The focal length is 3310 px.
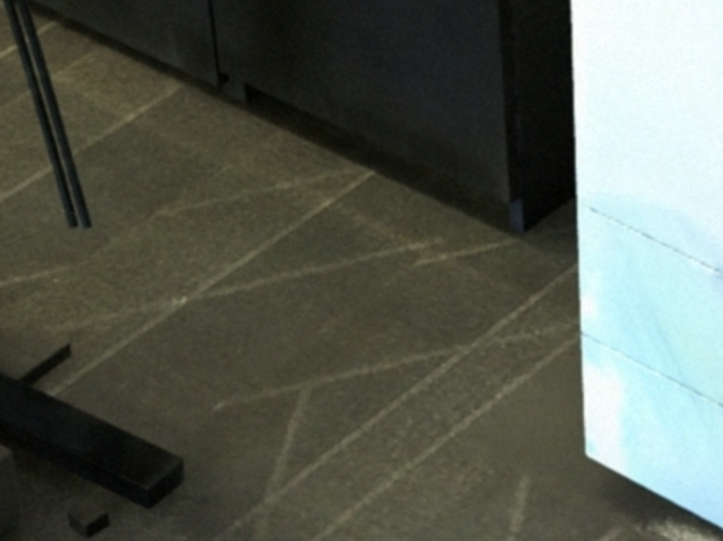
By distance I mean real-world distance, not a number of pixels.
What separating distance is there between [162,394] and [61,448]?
6.78 inches

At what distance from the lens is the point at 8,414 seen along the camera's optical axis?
348.0 centimetres

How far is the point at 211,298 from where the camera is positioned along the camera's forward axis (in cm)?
369.9

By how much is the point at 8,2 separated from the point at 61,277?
0.92 meters

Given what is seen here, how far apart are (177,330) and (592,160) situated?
698 mm

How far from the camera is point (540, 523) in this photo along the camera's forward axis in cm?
336.1

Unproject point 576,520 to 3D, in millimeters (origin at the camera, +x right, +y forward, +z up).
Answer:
(218, 3361, -254)

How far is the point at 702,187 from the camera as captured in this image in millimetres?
3030

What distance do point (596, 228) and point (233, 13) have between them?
2.813ft

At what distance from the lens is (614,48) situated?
3020 millimetres

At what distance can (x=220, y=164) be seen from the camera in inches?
153.86

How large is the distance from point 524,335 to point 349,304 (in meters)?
0.20

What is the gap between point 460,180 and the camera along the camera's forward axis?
12.327 ft

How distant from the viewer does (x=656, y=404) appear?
323.9 centimetres

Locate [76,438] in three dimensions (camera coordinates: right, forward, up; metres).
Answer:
(-0.296, 3.443, -0.174)

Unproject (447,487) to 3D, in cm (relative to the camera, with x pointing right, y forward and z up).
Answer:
(8.9, 341.5, -22.4)

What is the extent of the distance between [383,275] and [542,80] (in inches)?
11.11

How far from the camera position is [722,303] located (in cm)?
309.1
